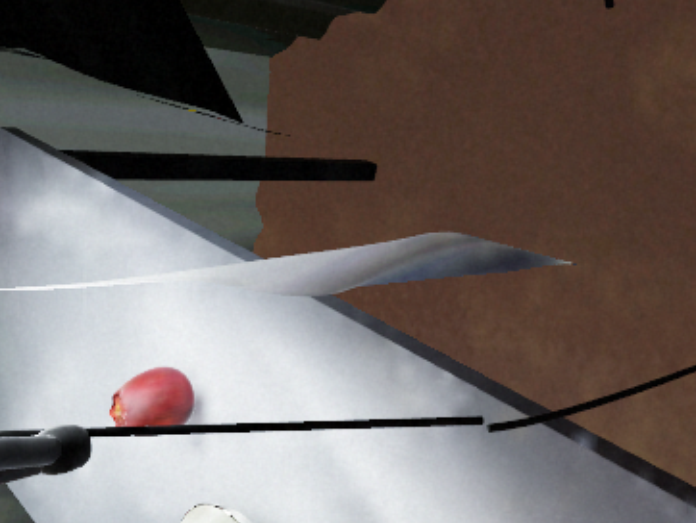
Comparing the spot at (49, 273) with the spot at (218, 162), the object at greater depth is the spot at (218, 162).
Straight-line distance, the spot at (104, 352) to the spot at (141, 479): 7 in.
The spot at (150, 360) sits 37 in from the camera.
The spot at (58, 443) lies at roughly 15 in from the camera.
